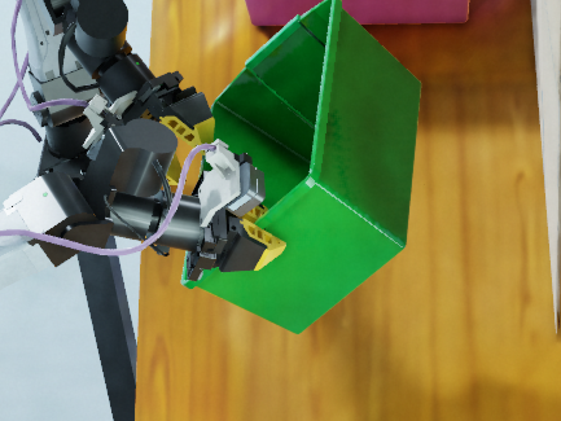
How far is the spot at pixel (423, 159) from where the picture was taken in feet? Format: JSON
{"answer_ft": 12.9}
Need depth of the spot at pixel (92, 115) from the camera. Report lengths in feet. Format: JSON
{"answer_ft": 11.4}
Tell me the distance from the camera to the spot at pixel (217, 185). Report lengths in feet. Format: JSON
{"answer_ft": 10.7}
